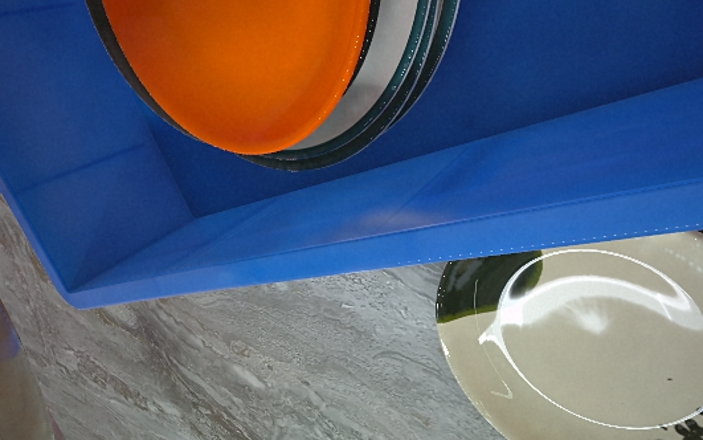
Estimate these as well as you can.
The cream plate at pixel (581, 365) appears at a camera distance of 10.4 inches.
The 3D distance between the spot at (450, 55) and the cream plate at pixel (581, 365) comes to 6.2 inches.
Out of the spot at (107, 407) and the spot at (66, 31), the one further from the camera is the spot at (107, 407).
The spot at (690, 126) appears at a camera distance of 5.9 inches.
The spot at (107, 407) and the spot at (690, 126) are 25.8 inches apart.
The z-distance from the camera to the spot at (450, 55) is 9.3 inches.
Relative to the camera, the spot at (45, 383) sits at a depth of 28.6 inches.
